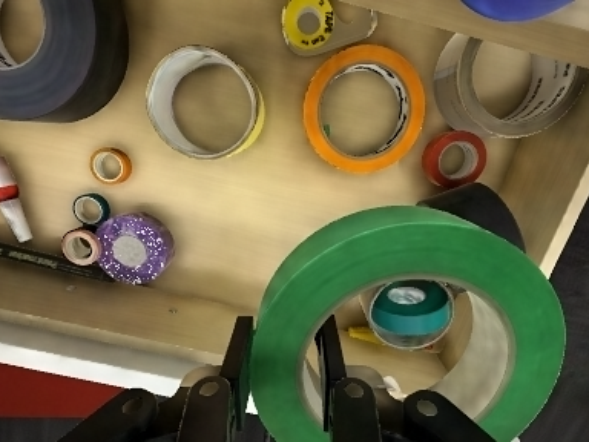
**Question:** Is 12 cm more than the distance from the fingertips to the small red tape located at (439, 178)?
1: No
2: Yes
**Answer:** 1: No

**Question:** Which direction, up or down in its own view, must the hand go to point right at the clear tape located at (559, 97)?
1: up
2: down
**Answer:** 1: up

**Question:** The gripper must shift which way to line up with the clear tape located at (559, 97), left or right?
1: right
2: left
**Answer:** 1: right

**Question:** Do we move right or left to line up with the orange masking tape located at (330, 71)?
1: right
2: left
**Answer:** 1: right

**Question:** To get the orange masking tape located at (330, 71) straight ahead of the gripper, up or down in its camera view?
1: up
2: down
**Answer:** 1: up

